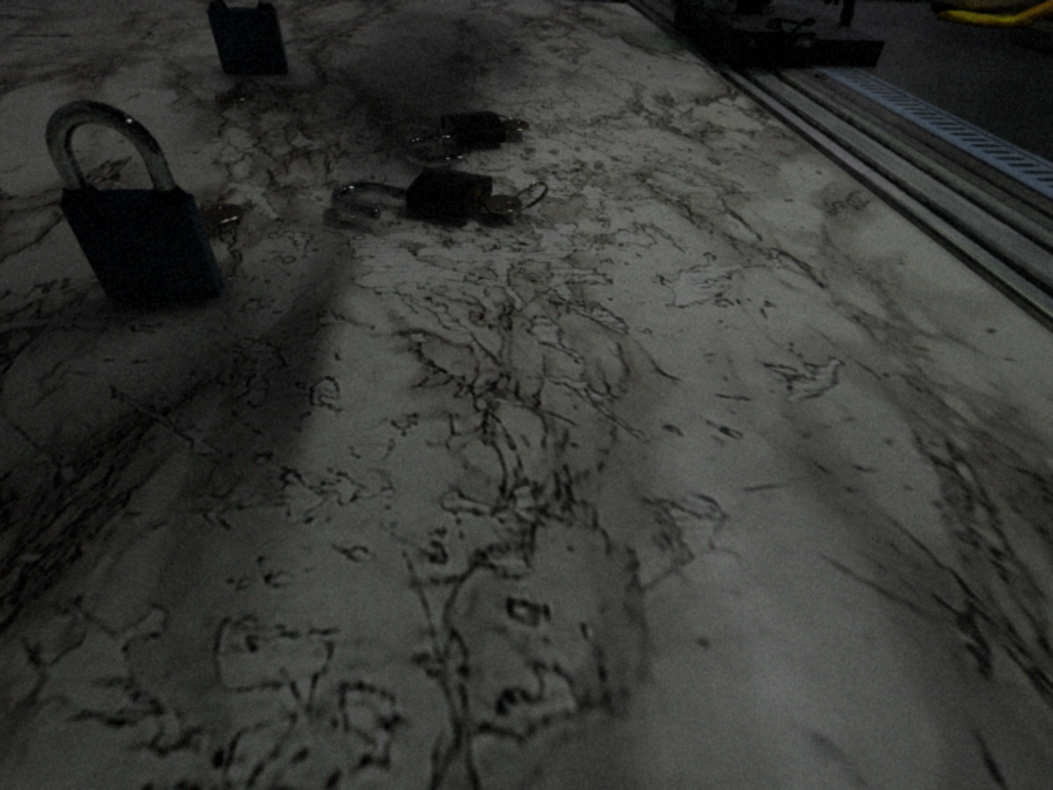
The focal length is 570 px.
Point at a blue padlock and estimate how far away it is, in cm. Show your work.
Location: (156, 232)
Opposite edges: (74, 234), (175, 183)
Apparent span = sqrt((175 - 74)**2 + (234 - 183)**2) = 113 px
Real span ~ 3.8 cm
Depth = focal length * real span / apparent span = 570 * 3.8 / 113 = 19.2 cm
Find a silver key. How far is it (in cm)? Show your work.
Location: (494, 203)
Opposite edges: (483, 207), (547, 192)
Apparent span = sqrt((547 - 483)**2 + (207 - 192)**2) = 66 px
Real span ~ 3.1 cm
Depth = focal length * real span / apparent span = 570 * 3.1 / 66 = 26.8 cm
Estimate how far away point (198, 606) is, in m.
0.120
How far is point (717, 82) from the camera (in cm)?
45.5
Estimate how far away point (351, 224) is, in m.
0.251
